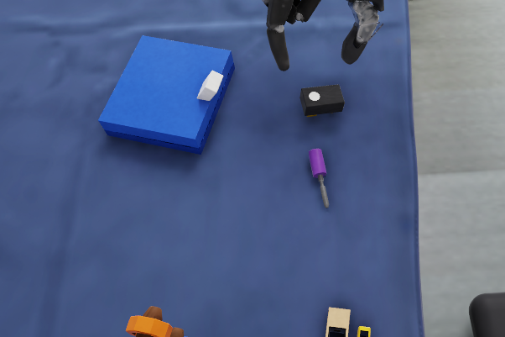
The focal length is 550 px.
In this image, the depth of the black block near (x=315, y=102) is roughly 546 millimetres.
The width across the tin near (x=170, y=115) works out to 106 millimetres.
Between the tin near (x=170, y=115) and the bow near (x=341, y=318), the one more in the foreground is the bow.
